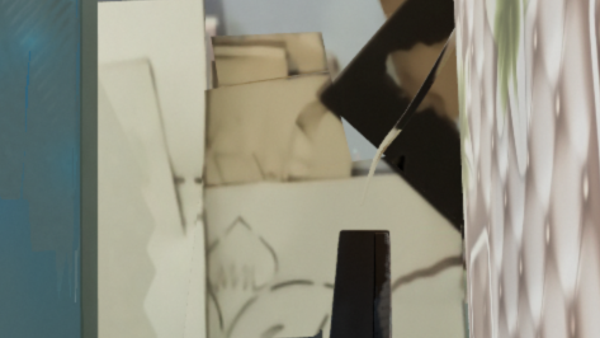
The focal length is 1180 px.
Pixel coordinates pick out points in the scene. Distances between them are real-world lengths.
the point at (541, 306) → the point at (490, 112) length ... 13 cm
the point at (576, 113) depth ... 28 cm
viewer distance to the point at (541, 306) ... 34 cm
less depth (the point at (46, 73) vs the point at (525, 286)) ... the point at (525, 286)
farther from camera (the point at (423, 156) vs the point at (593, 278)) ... the point at (423, 156)
